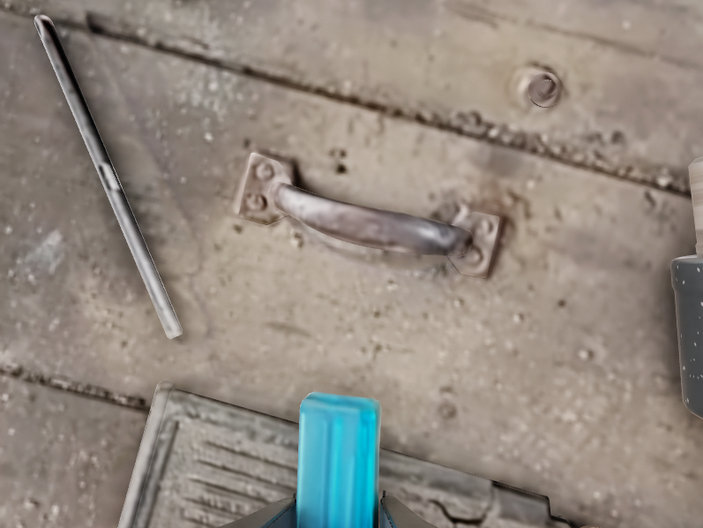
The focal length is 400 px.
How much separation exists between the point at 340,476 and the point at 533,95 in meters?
0.15

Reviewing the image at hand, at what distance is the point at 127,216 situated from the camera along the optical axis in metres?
0.15

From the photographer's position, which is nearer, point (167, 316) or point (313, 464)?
point (313, 464)

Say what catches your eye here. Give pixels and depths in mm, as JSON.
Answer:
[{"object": "thin grey metal rod", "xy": [130, 222], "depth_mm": 152}, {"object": "metal pull handle", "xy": [464, 250], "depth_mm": 150}]

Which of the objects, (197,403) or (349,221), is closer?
(349,221)

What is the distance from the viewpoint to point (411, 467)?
0.15 m

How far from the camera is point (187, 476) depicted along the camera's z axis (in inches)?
6.12

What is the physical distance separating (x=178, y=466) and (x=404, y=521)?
9.7 cm

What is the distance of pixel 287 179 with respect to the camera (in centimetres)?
15.4

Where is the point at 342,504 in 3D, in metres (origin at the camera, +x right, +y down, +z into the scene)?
(-0.002, 0.068, 0.117)

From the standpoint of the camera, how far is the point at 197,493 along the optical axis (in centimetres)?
15.6

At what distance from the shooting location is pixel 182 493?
0.511ft

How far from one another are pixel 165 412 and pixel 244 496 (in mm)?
43

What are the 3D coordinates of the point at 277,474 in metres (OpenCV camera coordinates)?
(-0.028, 0.078, 0.155)

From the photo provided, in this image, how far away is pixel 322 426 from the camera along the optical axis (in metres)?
0.12

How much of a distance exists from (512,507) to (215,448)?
0.11 m

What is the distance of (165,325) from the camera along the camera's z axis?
15.3 centimetres
